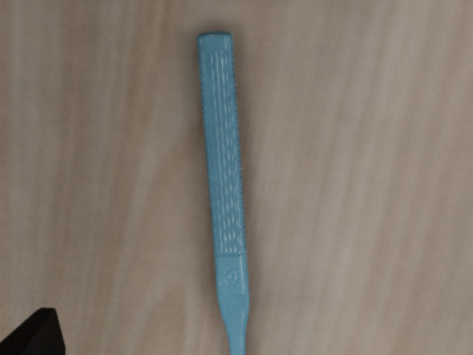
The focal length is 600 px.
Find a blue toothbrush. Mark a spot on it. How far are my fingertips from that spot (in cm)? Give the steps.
Where the fingertips would meet: pixel (282, 327), depth ≈ 12.2 cm
Blue toothbrush: pixel (214, 45), depth ≈ 18.9 cm
Ahead = object depth - fingertip depth = 18.9 - 12.2 = 6.7 cm
Right of the fingertips ≈ -1.8 cm
Down from the fingertips ≈ -7.0 cm
Total distance = √(ahead² + right² + down²) = √(6.7² + (-1.8)² + (-7.0)²) = 9.9 cm
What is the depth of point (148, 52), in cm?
19.6
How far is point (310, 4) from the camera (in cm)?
19.1
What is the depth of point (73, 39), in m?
0.194
